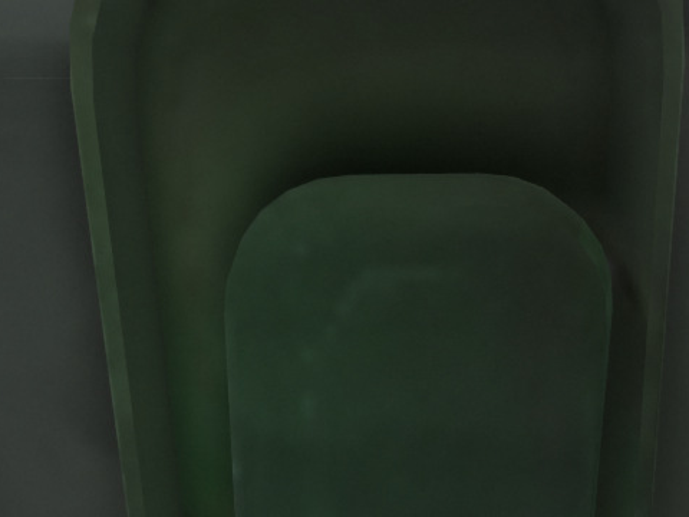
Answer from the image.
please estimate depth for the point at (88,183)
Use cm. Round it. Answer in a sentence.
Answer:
The point at (88,183) lies at roughly 11 centimetres from the camera.
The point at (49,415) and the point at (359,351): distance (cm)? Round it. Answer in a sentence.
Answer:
The point at (49,415) and the point at (359,351) sit about 6 centimetres from each other.
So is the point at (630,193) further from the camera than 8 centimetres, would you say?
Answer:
Yes.
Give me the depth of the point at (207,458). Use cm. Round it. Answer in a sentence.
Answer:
From where the picture was taken, the point at (207,458) is about 14 centimetres away.
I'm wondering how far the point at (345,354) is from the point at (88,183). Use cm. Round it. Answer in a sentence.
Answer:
The Euclidean distance from the point at (88,183) to the point at (345,354) measures 4 centimetres.
